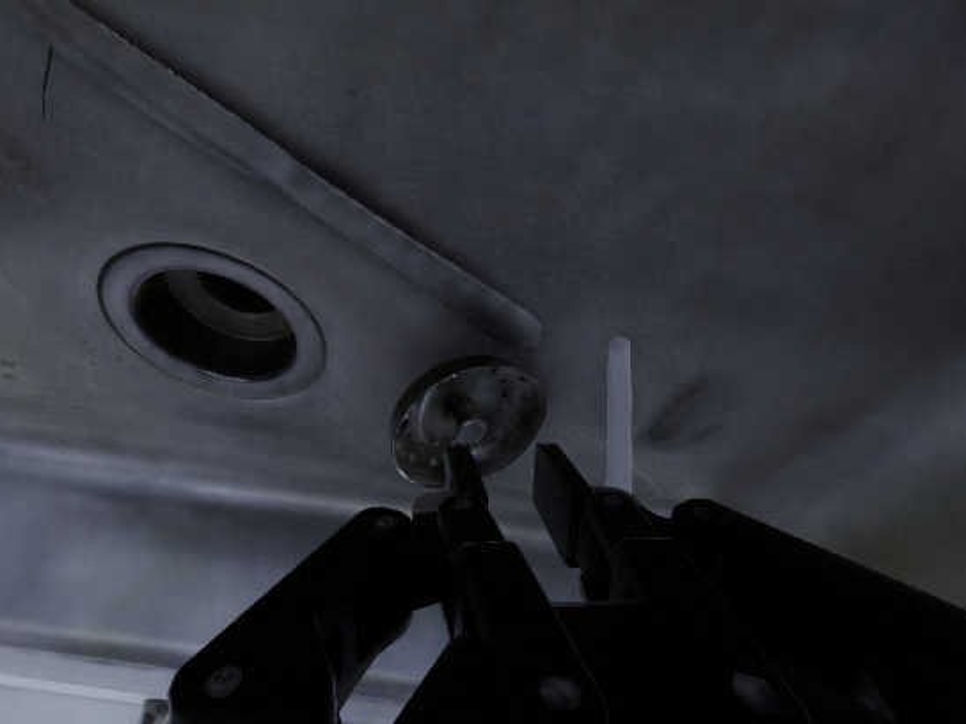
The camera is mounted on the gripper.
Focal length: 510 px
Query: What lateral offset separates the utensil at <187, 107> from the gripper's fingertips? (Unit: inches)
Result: left by 4.0 inches
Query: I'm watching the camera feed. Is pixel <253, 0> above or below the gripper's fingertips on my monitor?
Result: above
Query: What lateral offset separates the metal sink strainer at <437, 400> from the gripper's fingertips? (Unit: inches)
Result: left by 0.6 inches
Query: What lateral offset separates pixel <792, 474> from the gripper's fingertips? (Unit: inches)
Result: right by 7.3 inches
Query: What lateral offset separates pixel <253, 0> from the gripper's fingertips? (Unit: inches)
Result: left by 2.9 inches
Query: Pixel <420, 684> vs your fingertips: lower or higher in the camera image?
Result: lower
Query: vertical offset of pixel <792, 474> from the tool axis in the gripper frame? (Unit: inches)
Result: down by 2.1 inches
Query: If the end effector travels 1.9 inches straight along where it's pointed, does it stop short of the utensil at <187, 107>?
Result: no
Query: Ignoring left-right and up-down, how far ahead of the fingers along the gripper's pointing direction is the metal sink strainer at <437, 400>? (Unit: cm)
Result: 8.4 centimeters
